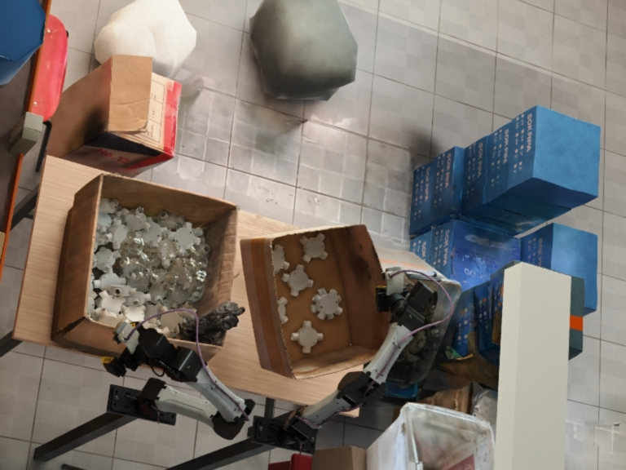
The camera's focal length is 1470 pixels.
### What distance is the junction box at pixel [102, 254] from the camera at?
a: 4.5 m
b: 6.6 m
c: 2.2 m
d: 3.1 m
a

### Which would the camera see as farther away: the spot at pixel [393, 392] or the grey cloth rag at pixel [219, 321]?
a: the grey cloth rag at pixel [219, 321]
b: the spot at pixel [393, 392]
b

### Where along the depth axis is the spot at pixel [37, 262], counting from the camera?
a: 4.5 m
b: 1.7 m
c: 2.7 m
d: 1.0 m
a

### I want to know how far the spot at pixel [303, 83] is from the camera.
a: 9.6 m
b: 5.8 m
b

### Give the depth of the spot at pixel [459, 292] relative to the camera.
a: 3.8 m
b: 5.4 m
b

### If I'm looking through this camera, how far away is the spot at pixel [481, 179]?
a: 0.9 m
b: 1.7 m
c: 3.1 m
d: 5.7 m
d

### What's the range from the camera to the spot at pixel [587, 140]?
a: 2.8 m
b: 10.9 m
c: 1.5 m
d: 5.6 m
d

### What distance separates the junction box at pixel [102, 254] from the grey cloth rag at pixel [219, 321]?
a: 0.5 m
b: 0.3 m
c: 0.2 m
a

